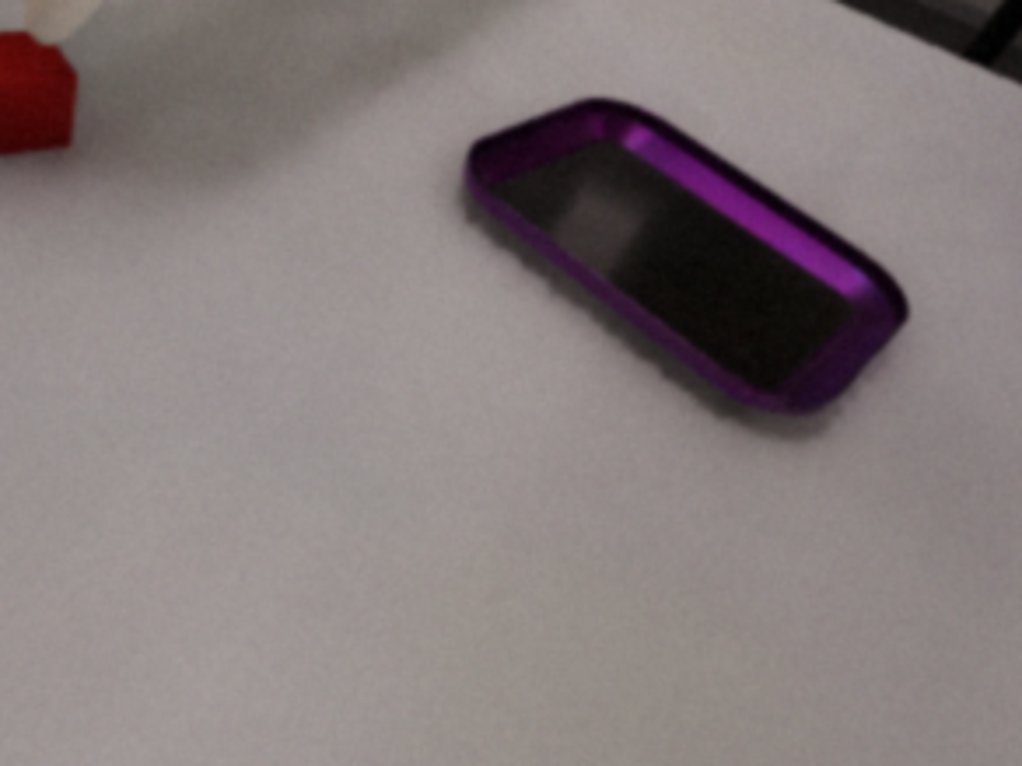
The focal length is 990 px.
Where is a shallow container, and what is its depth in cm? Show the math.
Position in the image: (670, 260)
Edge pixels: (504, 129), (864, 369)
Apparent size = sqrt((864 - 504)^2 + (369 - 129)^2) = 433 px
Physical size ≈ 11.0 cm
Distance from the camera = focal length * physical size / apparent size = 990 * 11.0 / 433 = 25.2 cm
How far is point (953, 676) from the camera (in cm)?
18.1
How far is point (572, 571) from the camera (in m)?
0.176
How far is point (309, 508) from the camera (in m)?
0.171
